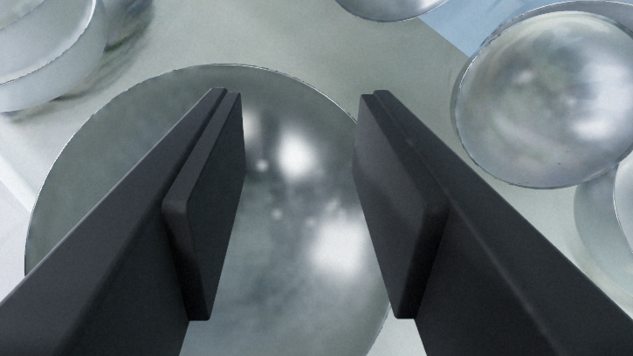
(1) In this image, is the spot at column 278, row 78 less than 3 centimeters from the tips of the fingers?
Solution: no
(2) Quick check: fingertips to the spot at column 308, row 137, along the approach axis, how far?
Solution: It's 2.2 inches.
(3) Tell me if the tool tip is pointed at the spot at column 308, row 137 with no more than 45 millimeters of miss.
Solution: yes
